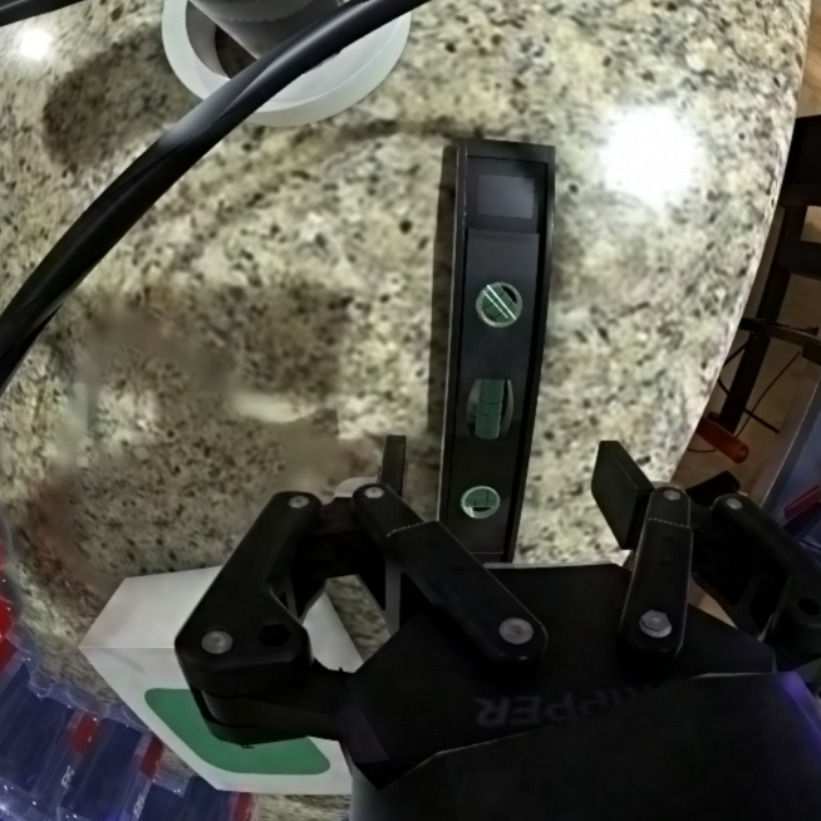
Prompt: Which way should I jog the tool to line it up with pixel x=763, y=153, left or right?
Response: To bring the tool in line with pixel x=763, y=153, nudge it right.

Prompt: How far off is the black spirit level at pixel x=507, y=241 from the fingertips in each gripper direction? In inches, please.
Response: Along the gripper's own axes, the black spirit level is offset from the fingertips by 0.2 in right, 2.9 in up and 1.5 in forward.

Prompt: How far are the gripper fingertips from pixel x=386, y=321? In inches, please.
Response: The distance from the fingertips to pixel x=386, y=321 is 3.1 in.

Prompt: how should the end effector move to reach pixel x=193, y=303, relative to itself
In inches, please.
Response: From the current fingertip position, pixel x=193, y=303 is reached by moving 5.3 in left, 1.9 in up and 2.1 in forward.

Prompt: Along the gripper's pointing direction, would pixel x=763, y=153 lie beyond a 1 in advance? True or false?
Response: True

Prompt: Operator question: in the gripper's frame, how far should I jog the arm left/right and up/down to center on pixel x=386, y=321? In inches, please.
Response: To line the gripper up with pixel x=386, y=321 in its own frame, it should move 1.7 in left and 1.4 in up.

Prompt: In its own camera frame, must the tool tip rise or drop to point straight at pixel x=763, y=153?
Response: Judging by the wrist camera, the tool tip reaches alignment with pixel x=763, y=153 by moving up.

